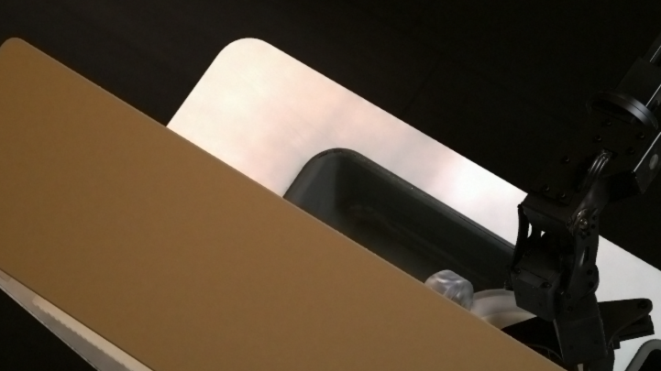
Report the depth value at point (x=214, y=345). 115.1 cm.
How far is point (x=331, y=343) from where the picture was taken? 114.1 cm.
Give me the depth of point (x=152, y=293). 116.7 cm.
